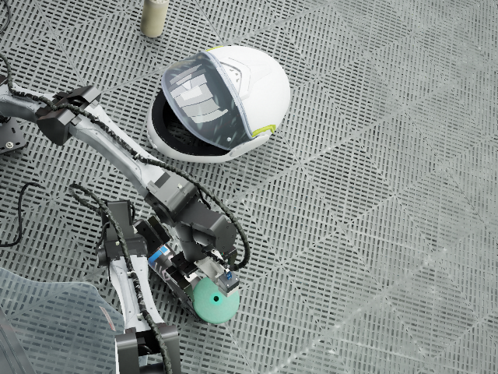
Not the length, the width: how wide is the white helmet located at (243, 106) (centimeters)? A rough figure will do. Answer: 33
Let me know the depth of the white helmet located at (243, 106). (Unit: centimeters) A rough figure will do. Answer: 128
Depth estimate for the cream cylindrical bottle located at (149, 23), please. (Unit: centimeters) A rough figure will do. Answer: 149
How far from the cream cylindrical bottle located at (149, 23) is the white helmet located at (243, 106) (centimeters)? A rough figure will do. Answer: 40
